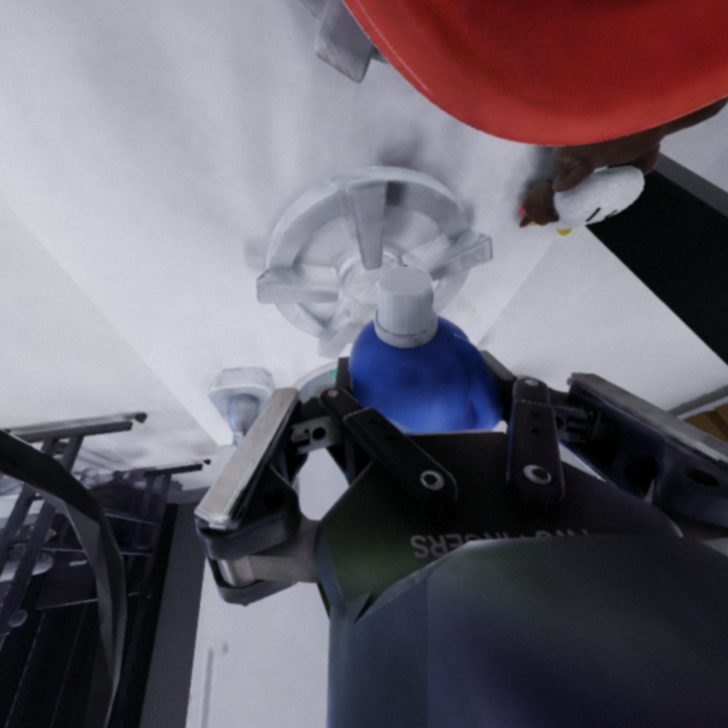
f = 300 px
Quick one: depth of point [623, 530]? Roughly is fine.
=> The distance between the lens and point [623, 530] is 7 centimeters.
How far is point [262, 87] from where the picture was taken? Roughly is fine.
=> Measured from the camera, point [262, 87] is 11 centimeters away.
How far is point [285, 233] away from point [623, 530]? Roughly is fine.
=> Going straight from point [285, 233] to point [623, 530] covers 16 centimeters.
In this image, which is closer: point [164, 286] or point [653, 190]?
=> Comparing point [164, 286] and point [653, 190], the smaller distance from the camera belongs to point [164, 286].
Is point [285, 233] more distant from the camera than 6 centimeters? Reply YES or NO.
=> YES.
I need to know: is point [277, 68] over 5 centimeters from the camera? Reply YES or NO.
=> YES.
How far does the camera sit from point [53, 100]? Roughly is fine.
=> Looking through the camera, point [53, 100] is about 10 centimeters away.
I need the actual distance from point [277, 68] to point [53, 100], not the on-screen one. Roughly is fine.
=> As the crow flies, point [277, 68] to point [53, 100] is 8 centimeters.
